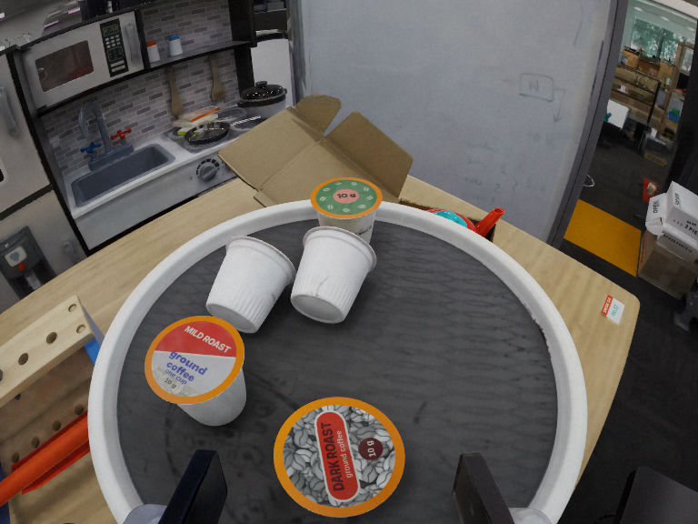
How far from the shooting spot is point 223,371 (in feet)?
0.493

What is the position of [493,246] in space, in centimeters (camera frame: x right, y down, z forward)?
(10.9, -1.2, 26.0)

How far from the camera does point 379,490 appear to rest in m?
0.113

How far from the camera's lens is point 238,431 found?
171mm

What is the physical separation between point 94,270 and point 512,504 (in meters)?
0.638

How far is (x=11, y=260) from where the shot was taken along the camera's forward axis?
1.655 feet

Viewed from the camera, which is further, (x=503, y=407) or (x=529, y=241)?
(x=529, y=241)

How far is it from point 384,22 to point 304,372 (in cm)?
113.8

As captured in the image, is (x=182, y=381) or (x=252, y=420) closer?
(x=182, y=381)

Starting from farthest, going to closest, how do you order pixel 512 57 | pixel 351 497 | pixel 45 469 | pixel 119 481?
pixel 512 57 → pixel 45 469 → pixel 119 481 → pixel 351 497

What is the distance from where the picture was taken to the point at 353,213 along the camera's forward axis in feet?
0.774

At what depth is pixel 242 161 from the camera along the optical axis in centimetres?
41.2

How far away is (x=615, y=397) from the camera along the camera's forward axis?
113.7cm

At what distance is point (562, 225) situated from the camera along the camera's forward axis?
3.287 ft

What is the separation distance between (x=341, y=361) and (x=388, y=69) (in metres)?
1.118

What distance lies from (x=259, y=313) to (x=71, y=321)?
24.1 centimetres

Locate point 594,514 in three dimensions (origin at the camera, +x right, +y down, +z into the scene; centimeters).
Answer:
(82.7, 84.9, 81.1)
